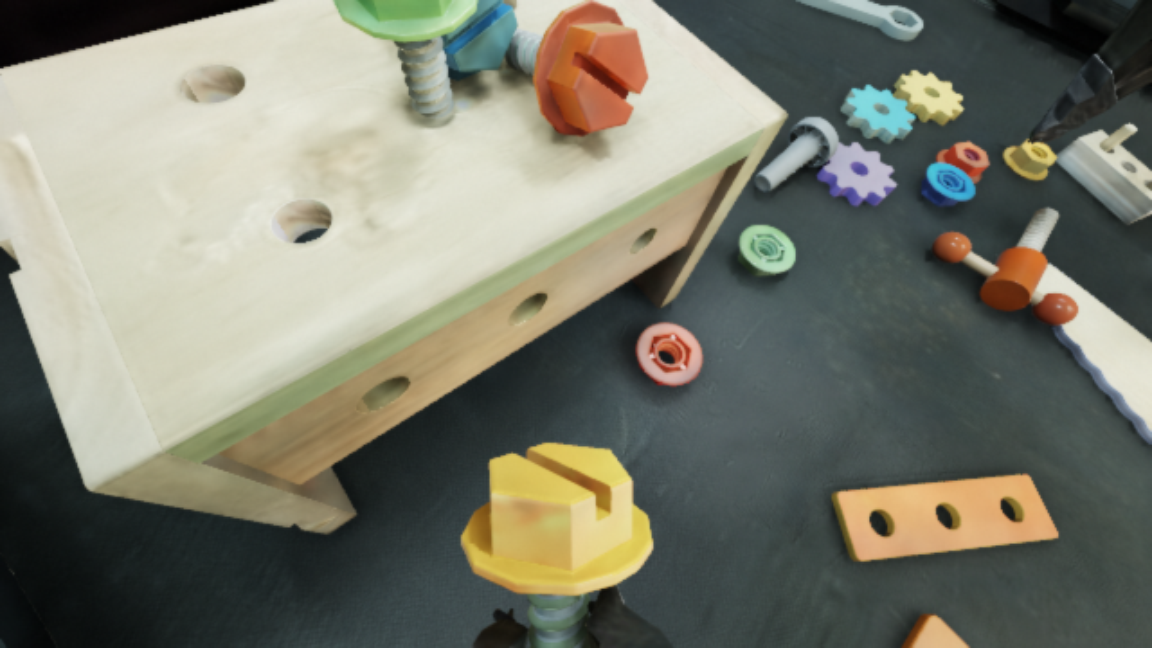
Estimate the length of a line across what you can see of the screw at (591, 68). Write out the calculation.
Real size ≈ 3.0 cm
Opposite edges: (536, 92), (640, 47)
Apparent size = √((640 - 536)² + (92 - 47)²) = 113 px
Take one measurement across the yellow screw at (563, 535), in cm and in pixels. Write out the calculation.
Real size ≈ 2.6 cm
Opposite edges: (498, 584), (631, 485)
Apparent size = √((631 - 498)² + (584 - 485)²) = 166 px
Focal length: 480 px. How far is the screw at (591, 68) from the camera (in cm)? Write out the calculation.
Depth = focal length · real size / apparent size = 480 · 3.0 / 113 = 12.7 cm
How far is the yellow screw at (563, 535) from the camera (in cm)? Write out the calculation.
Depth = focal length · real size / apparent size = 480 · 2.6 / 166 = 7.5 cm
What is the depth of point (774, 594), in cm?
21.1
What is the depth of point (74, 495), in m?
0.195
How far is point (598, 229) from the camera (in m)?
0.138
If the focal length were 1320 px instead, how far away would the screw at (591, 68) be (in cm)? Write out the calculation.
Depth = focal length · real size / apparent size = 1320 · 3.0 / 113 = 35.0 cm
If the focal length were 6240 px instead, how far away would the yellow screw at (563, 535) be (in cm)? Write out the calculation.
Depth = focal length · real size / apparent size = 6240 · 2.6 / 166 = 97.7 cm
